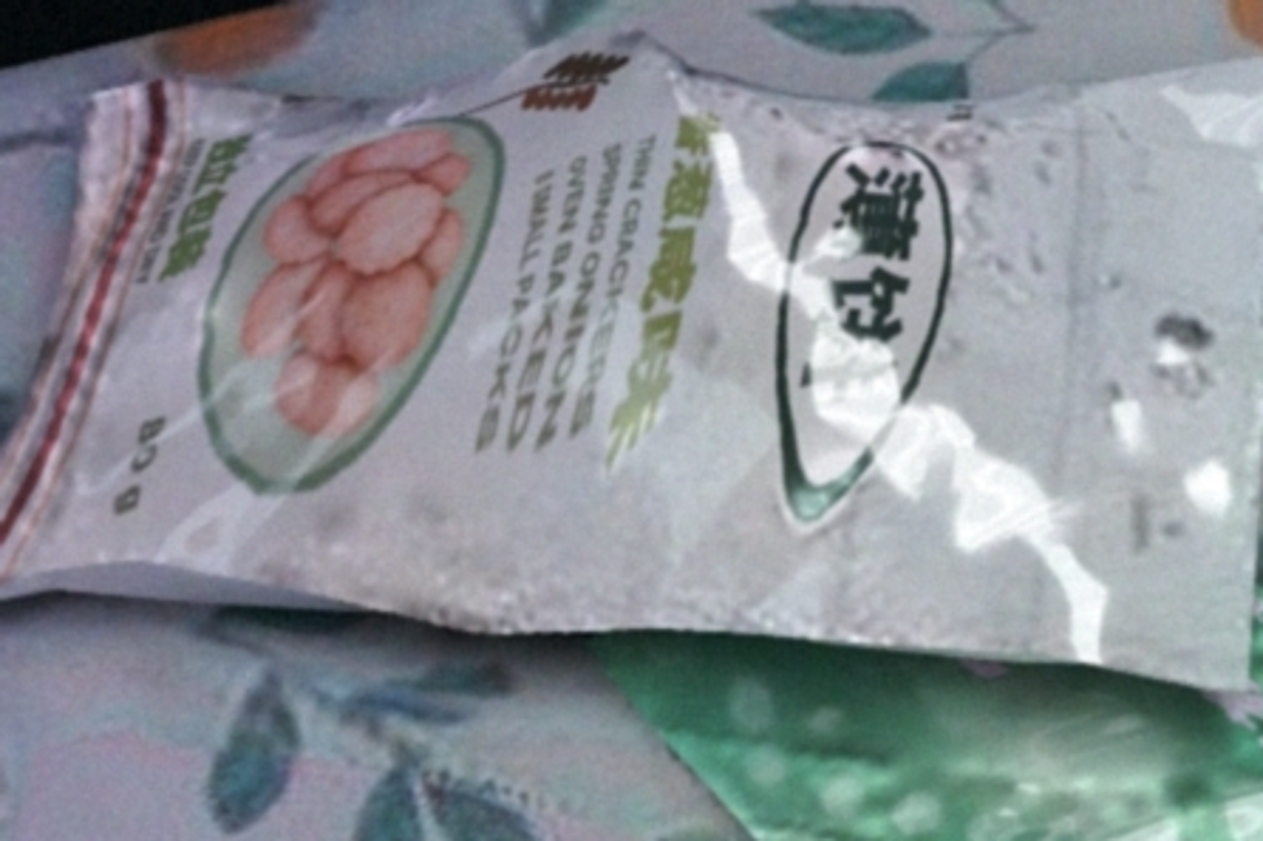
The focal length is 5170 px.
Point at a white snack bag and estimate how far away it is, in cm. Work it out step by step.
Pixel: (278, 332)
Edges: (620, 628), (658, 39)
Apparent size = sqrt((658 - 620)^2 + (628 - 39)^2) = 590 px
True size: about 9.6 cm
Distance from the camera = focal length * true size / apparent size = 5170 * 9.6 / 590 = 84.1 cm
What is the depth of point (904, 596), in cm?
81.0
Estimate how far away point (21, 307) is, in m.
0.882
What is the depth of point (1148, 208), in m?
0.841
